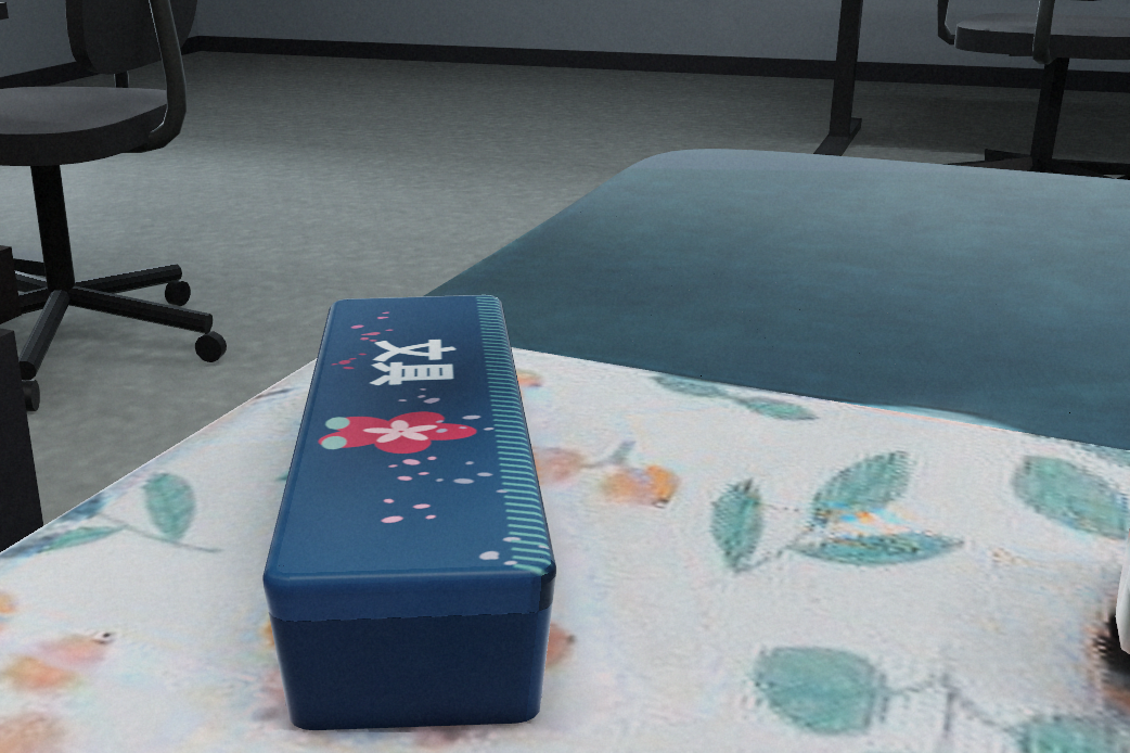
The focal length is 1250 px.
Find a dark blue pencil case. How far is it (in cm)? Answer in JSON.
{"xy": [425, 688], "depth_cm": 24.2}
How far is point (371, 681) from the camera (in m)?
0.24
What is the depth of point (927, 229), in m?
0.57
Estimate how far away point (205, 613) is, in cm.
28.6
